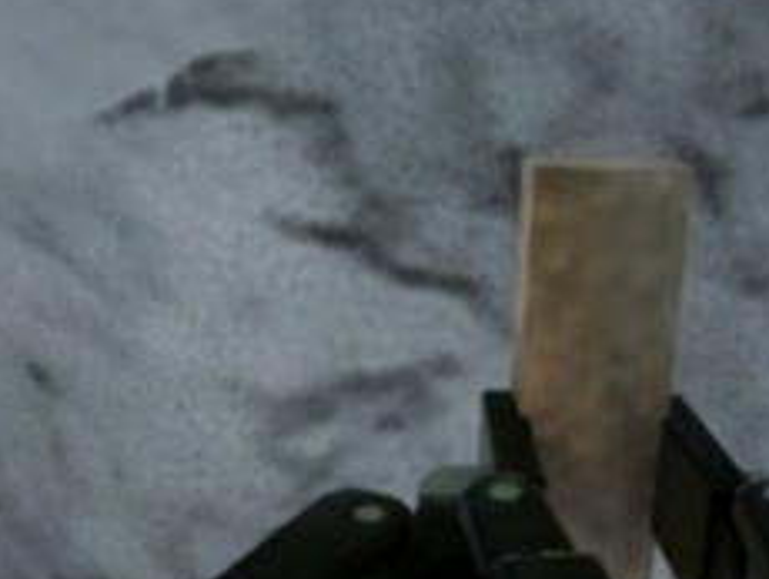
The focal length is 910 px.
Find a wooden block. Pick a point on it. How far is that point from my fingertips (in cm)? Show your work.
Where the fingertips would meet: pixel (576, 441), depth: about 16.9 cm
Wooden block: pixel (600, 409), depth: about 15.3 cm
Ahead = object depth - fingertip depth = 15.3 - 16.9 = -1.6 cm
Right of the fingertips: about 0.1 cm
Down from the fingertips: about -0.8 cm
Distance = sqrt(ahead^2 + right^2 + down^2) = sqrt((-1.6)^2 + 0.1^2 + (-0.8)^2) = 1.8 cm
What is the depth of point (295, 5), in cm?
21.1
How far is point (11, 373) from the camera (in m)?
0.235
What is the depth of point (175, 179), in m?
0.222
